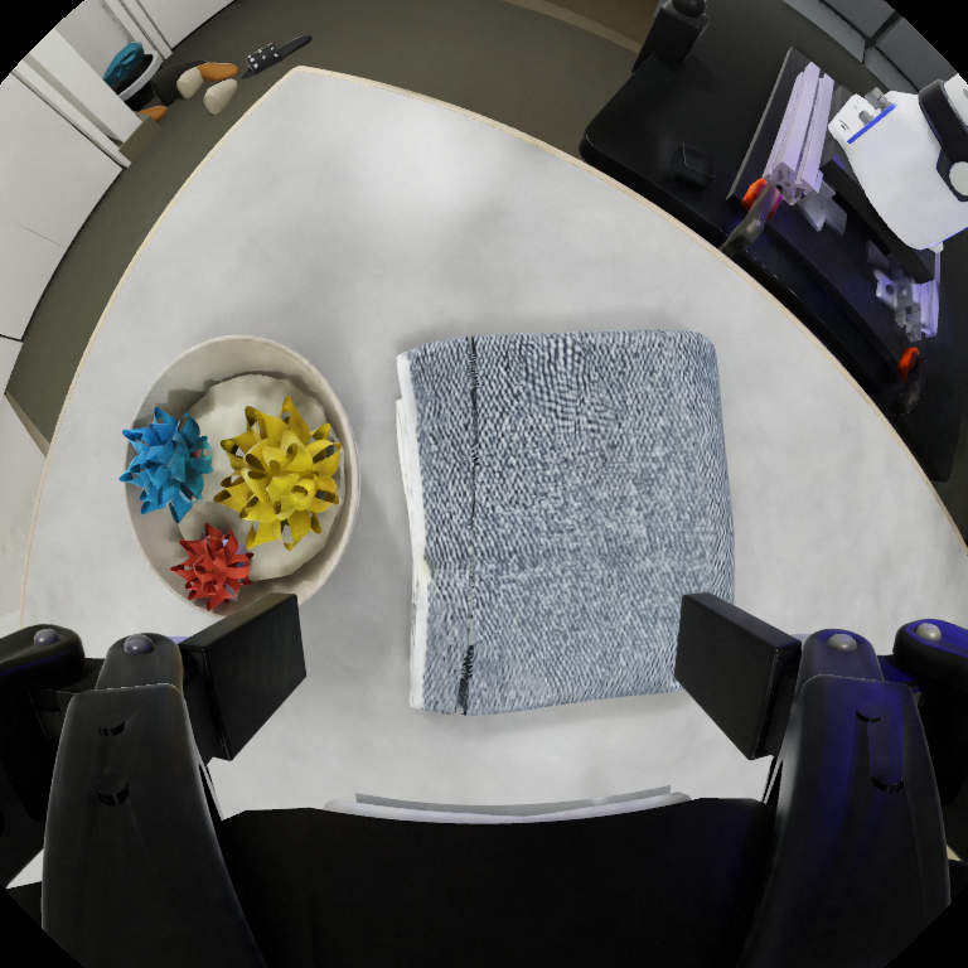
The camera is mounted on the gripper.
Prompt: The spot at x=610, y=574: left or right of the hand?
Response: right

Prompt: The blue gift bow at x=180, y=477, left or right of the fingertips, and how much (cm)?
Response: left 16 centimeters

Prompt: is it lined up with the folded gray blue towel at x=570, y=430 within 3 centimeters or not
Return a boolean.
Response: false

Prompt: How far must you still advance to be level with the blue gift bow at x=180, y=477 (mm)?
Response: 80 millimeters

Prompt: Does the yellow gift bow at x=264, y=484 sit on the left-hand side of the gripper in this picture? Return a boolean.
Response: true

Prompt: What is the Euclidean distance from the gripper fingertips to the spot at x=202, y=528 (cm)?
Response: 21 centimeters

